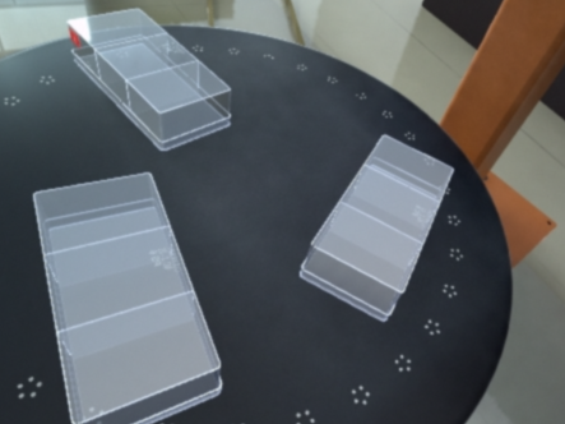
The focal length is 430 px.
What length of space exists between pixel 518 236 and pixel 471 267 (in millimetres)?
801

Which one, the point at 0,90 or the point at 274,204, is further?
the point at 0,90

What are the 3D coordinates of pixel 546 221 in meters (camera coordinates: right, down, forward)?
(0.788, 0.028, 1.202)

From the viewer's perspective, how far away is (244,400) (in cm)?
35.7

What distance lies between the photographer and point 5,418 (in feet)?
1.09

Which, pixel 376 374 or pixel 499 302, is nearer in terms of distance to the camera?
pixel 376 374

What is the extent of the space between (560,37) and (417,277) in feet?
1.91

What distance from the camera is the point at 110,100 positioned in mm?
572

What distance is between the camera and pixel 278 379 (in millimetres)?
370

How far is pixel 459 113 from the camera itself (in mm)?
941

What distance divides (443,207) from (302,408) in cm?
31.1

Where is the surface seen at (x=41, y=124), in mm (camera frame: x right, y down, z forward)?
(-271, -99, 527)

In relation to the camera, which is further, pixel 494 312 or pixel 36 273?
pixel 494 312

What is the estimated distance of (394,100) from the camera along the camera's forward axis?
0.68 metres

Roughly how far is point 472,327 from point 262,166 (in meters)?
0.30

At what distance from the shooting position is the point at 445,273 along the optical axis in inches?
18.42

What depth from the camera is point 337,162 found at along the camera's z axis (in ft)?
1.84
